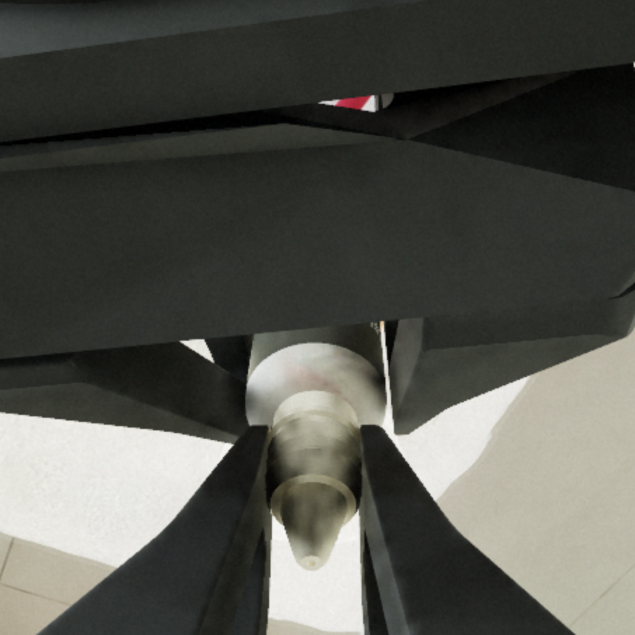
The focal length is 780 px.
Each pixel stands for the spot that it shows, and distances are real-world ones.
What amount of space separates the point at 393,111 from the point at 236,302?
0.87 inches

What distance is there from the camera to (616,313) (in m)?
0.064

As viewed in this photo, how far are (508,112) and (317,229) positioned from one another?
1.7 cm

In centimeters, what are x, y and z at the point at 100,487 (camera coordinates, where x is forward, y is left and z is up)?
(36.7, 10.4, -8.1)

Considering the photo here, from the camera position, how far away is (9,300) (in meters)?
0.063

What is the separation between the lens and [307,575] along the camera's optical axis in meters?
0.399

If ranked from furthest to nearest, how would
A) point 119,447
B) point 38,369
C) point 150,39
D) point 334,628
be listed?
point 334,628 → point 119,447 → point 38,369 → point 150,39

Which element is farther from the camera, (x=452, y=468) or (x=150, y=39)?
(x=452, y=468)

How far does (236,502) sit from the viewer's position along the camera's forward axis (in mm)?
85

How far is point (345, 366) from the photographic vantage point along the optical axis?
0.113 metres

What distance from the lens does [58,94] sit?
47 millimetres

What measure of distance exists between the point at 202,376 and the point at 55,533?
0.318 meters

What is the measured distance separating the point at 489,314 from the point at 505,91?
0.71 inches

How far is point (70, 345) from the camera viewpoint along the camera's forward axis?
0.066 meters

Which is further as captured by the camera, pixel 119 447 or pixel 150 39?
pixel 119 447

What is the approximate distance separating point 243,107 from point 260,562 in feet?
0.235

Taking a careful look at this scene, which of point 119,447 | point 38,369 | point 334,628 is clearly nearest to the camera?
point 38,369

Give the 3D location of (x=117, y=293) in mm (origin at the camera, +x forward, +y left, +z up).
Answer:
(63, 16, 2)

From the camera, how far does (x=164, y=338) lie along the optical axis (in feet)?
0.214

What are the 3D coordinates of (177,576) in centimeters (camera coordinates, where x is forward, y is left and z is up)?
(7.0, 1.3, -2.4)

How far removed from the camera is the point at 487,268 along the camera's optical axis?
0.061m

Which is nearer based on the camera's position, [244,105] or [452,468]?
[244,105]

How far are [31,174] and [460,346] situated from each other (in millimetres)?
37
